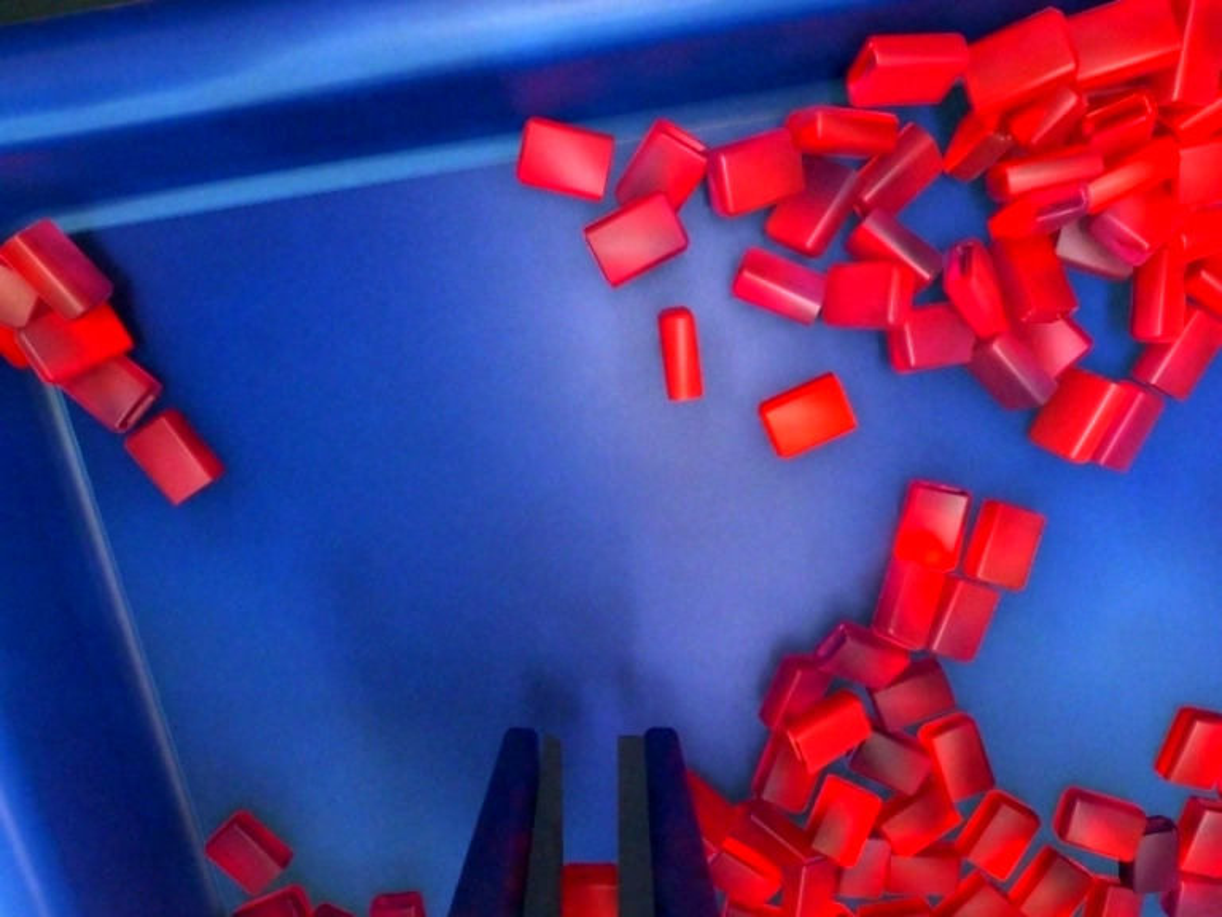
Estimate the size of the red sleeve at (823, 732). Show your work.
Physical size ≈ 1.2 cm
Edge pixels: (794, 752), (863, 706)
Size in the image = √((863 - 794)² + (752 - 706)²) = 83 px
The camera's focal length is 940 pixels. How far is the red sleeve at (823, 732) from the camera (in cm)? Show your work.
Depth = focal length × physical size / size in the image = 940 × 1.2 / 83 = 13.6 cm
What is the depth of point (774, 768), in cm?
13.7
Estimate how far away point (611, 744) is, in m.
0.143
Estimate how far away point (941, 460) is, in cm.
13.0
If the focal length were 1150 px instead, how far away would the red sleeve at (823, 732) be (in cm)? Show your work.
Depth = focal length × physical size / size in the image = 1150 × 1.2 / 83 = 16.6 cm
